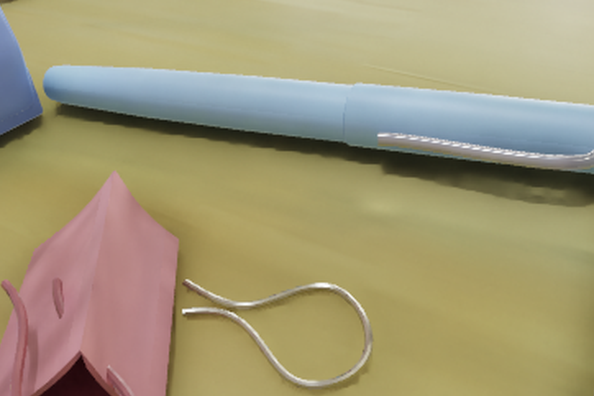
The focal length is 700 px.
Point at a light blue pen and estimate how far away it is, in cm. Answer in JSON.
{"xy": [504, 127], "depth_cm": 14.7}
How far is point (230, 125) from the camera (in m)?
0.175
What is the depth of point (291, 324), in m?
0.123
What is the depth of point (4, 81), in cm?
18.1
